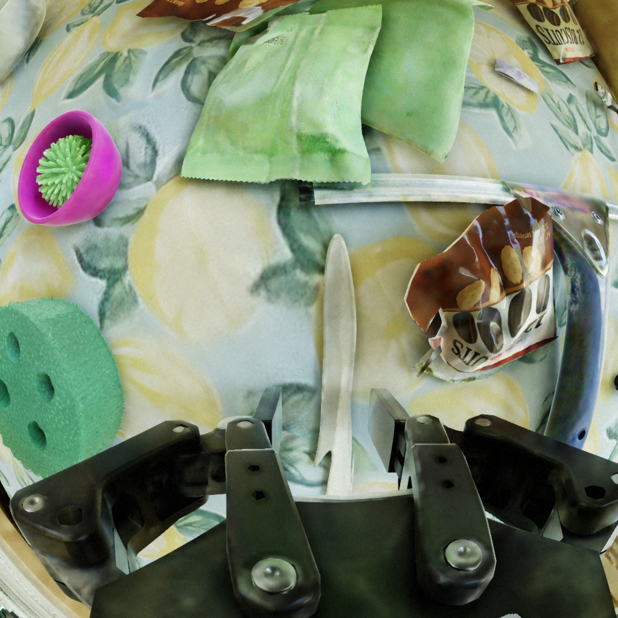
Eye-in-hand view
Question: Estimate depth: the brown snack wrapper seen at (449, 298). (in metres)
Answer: Maybe 0.103 m.

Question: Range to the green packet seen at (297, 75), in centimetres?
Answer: Around 10.0 cm.

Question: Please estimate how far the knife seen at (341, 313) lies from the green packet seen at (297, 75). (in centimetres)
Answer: My estimate is 10.6 cm.

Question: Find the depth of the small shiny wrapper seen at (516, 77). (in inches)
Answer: Depth: 4.6 in.

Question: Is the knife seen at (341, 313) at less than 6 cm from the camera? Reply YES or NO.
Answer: NO

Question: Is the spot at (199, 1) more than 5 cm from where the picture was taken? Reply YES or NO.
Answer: YES

